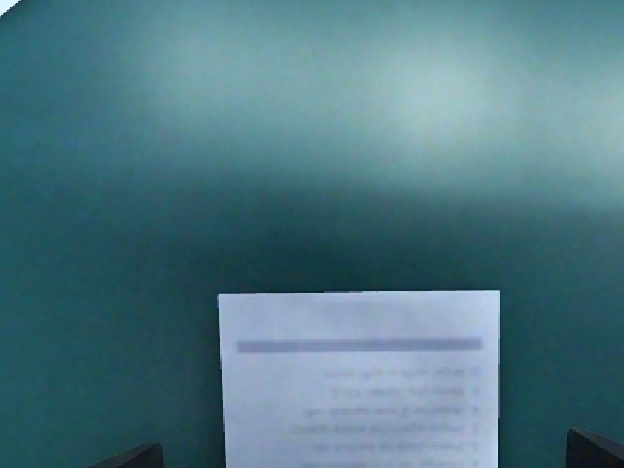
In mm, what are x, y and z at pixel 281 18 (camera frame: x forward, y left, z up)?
(128, 6, 40)

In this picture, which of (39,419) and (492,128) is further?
(39,419)

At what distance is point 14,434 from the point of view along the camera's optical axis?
15.8cm

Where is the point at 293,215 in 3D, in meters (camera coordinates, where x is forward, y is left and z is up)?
(0.138, 0.004, 0.004)

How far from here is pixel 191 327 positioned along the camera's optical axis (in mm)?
147

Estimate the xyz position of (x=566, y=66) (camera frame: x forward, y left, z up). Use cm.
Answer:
(12.5, -4.8, 3.2)

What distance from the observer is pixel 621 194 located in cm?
13.0

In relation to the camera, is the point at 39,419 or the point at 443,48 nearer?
the point at 443,48

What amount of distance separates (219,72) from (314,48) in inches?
0.74

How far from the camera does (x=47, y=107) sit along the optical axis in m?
0.137

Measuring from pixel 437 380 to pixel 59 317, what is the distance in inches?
3.13

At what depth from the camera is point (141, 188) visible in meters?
0.140

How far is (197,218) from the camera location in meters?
0.140

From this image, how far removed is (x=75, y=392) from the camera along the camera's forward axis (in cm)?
15.4

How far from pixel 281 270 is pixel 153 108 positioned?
0.040 meters

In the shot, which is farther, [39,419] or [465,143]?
[39,419]

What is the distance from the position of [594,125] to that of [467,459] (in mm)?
74

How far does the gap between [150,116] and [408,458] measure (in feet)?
0.286

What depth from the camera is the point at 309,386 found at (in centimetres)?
14.5

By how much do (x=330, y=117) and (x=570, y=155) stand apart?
4.7cm

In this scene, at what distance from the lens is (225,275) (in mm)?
143
